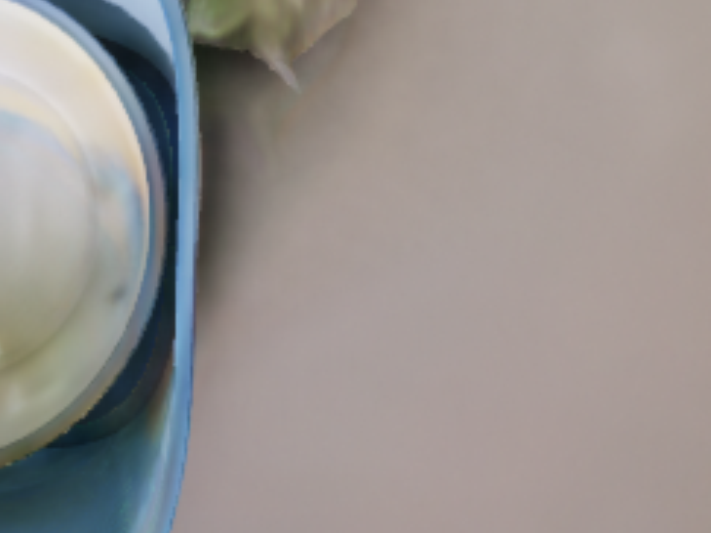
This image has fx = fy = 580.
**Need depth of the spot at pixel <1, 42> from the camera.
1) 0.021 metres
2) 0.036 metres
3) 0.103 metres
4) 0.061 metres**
3

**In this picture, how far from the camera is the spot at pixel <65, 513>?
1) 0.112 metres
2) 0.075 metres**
1

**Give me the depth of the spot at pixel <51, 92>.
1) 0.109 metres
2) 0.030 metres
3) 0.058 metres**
1

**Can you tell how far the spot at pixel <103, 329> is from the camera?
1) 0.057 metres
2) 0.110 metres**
2

